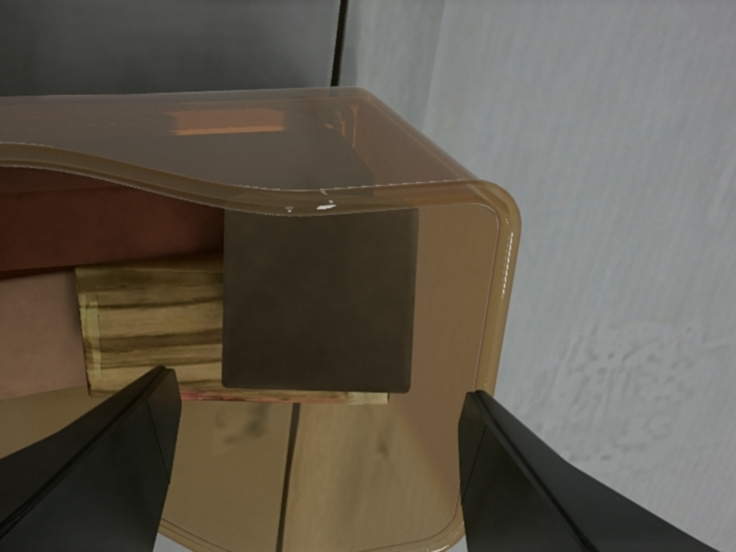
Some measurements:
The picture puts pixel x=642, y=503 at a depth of 31.4 cm.
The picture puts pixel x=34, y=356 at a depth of 17.9 cm.
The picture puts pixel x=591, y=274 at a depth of 25.1 cm.
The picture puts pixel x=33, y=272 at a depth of 17.1 cm.
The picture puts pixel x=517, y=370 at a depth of 26.2 cm.
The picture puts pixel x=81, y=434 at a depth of 10.2 cm.
